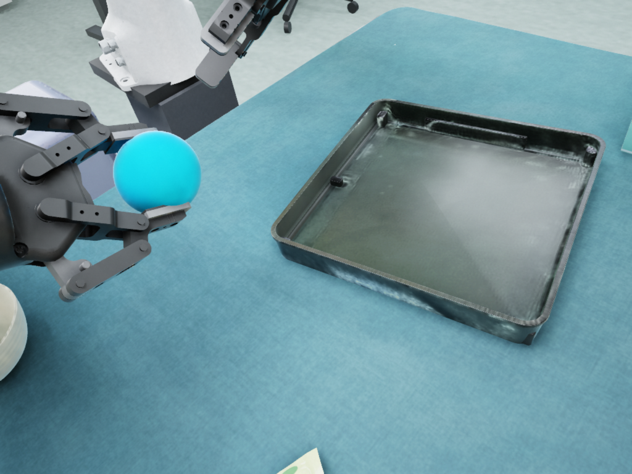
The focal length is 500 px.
Q: Which lies at the greater depth: the black tray @ (487, 187) or the blue ball @ (149, 183)?
A: The black tray
Q: Can you tell how much farther the camera is from the spot at pixel (450, 421) than from the spot at pixel (6, 171)?
A: 4.2 in
Q: Compute the depth of the spot at pixel (440, 292) in camera coordinates.
A: 17.5 in
Q: Next, the distance between the blue ball @ (149, 183) and the black tray @ (487, 187).
A: 15.3 in
Q: How far from the camera would you say the spot at pixel (175, 254) is?
A: 22.6 in
Q: Which one is closer up, the spot at pixel (310, 236) or the spot at pixel (592, 458)?
A: The spot at pixel (592, 458)
Q: Depth reading at the spot at pixel (569, 236)?
A: 18.4 in
